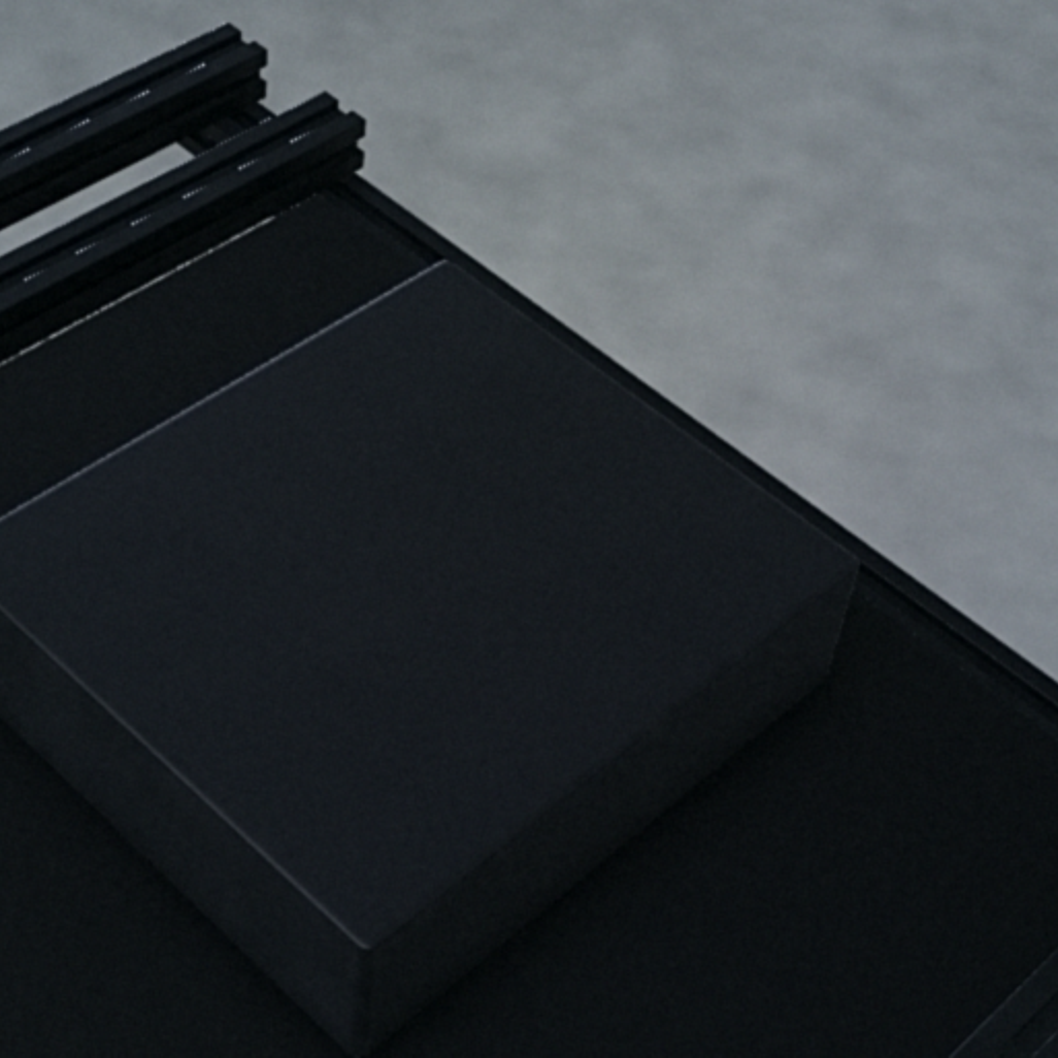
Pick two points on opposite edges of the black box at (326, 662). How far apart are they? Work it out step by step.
Real size ≈ 26.7 cm
Edge pixels: (119, 832), (643, 404)
Apparent size = √((643 - 119)² + (832 - 404)²) = 677 px
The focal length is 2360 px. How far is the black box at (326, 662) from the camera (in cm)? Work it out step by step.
Depth = focal length × real size / apparent size = 2360 × 26.7 / 677 = 93.1 cm
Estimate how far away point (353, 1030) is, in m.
0.801
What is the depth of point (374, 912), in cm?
77.4
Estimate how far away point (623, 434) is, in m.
0.941
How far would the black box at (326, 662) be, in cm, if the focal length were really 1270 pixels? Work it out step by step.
Depth = focal length × real size / apparent size = 1270 × 26.7 / 677 = 50.1 cm
